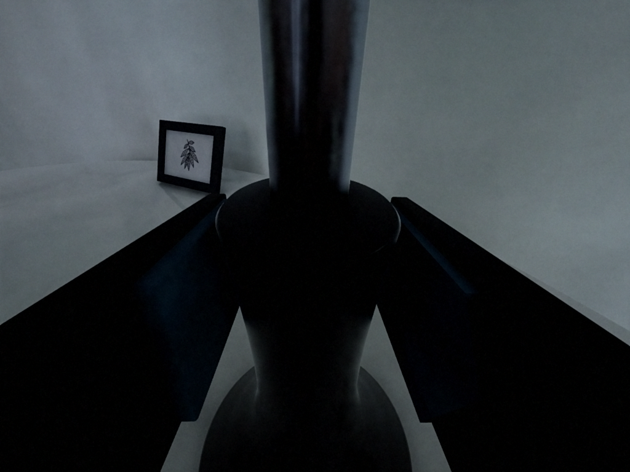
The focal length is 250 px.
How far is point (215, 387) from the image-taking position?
18.3 cm

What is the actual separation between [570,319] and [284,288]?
0.108 feet

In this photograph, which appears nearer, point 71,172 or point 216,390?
point 216,390

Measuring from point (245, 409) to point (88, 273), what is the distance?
10.2 centimetres

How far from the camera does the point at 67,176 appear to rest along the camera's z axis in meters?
0.537

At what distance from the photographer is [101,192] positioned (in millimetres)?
469

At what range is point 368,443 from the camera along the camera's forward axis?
0.318 feet

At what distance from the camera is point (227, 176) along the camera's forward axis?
537 millimetres

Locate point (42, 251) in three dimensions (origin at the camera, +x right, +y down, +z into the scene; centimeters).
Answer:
(-34.8, 2.0, 31.7)

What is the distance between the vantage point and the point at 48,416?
2.1cm

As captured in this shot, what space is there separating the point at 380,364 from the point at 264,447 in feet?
0.443

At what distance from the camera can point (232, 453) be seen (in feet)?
0.329

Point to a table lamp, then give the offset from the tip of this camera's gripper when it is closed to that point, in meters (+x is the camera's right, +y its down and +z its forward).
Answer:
(319, 228), offset (0.003, -0.004, -0.030)

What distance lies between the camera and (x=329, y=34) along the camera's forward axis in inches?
1.12

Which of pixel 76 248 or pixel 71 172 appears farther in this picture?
pixel 71 172

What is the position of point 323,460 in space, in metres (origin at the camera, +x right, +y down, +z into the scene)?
(0.003, 0.072, 0.080)

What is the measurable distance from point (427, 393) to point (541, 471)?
0.058 feet

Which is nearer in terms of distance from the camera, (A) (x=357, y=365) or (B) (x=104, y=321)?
(B) (x=104, y=321)
